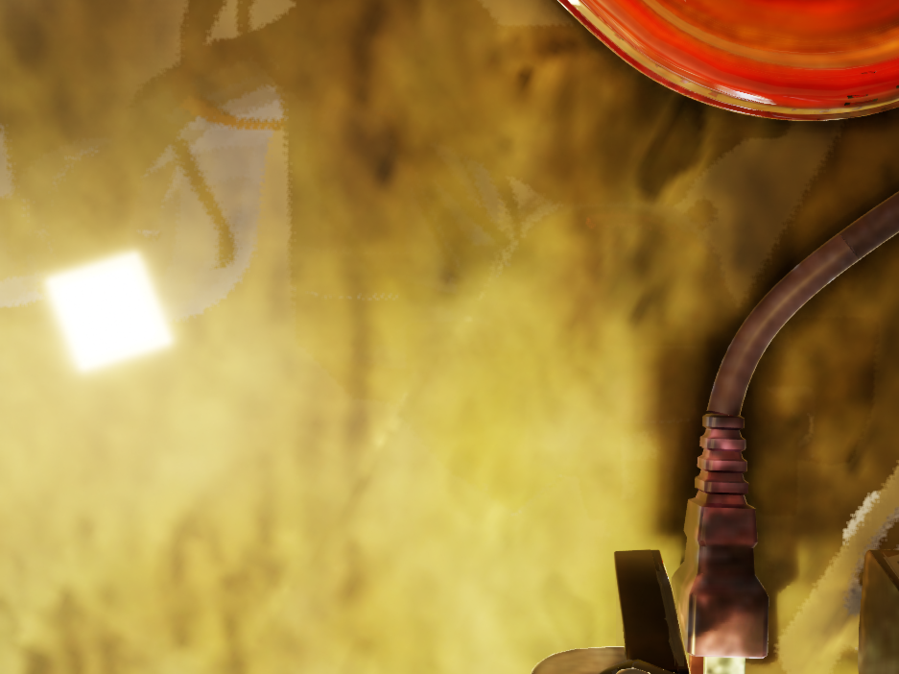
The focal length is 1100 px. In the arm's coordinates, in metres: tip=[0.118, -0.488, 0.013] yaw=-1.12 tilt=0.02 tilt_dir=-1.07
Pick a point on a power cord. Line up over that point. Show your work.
Power cord: pixel (720, 619)
Going straight down, the gripper lands at: (739, 577)
Error right in the picture ≈ -0.004 m
Error up in the picture ≈ -0.005 m
Picture right, in the arm's axes = (cos(yaw), sin(yaw)) = (cos(-1.12), sin(-1.12)) = (0.436, -0.900)
Picture up, in the arm's axes = (-sin(yaw), cos(yaw)) = (0.900, 0.436)
Move = error right × picture right + error up × picture up = -0.004 × (0.436, -0.900) + (-0.005) × (0.900, 0.436) = (-0.006, 0.001) m
New position = tip + move = (0.118, -0.488) + (-0.006, 0.001) = (0.112, -0.487) m
Length of the move = √((-0.006)² + 0.001²) = 0.006 m
Lined up to begin with (within 0.02 m)? 0.006 < 0.02, so yes
